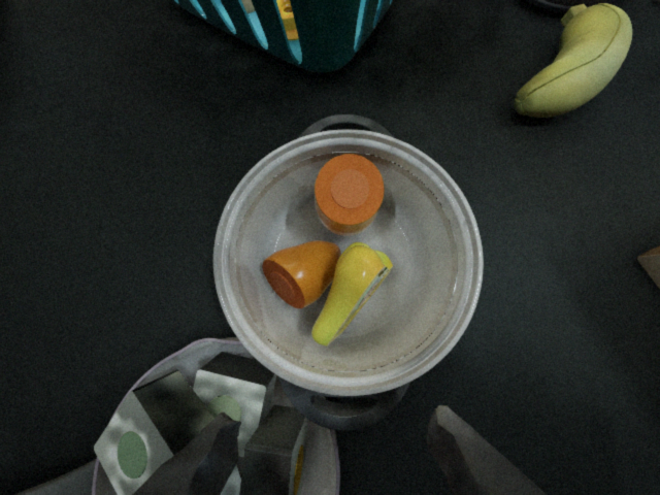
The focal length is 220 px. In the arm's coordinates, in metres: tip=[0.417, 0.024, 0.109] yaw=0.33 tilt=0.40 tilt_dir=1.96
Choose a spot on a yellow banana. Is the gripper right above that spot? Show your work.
Yellow banana: pixel (602, 43)
Spot straight below the gripper: (334, 397)
Error right in the picture ≈ 0.167 m
Error up in the picture ≈ 0.195 m
Picture right, in the arm's axes = (cos(yaw), sin(yaw)) = (cos(0.33), sin(0.33)) = (0.946, 0.324)
Picture up, in the arm's axes = (-sin(yaw), cos(yaw)) = (-0.324, 0.946)
Move = error right × picture right + error up × picture up = 0.167 × (0.946, 0.324) + 0.195 × (-0.324, 0.946) = (0.095, 0.239) m
Goal = tip + move = (0.417, 0.024) + (0.095, 0.239) = (0.512, 0.263) m
Distance to move = √(0.095² + 0.239²) = 0.257 m
Lined up (within 0.02 m)? 0.257 ≥ 0.02, so no
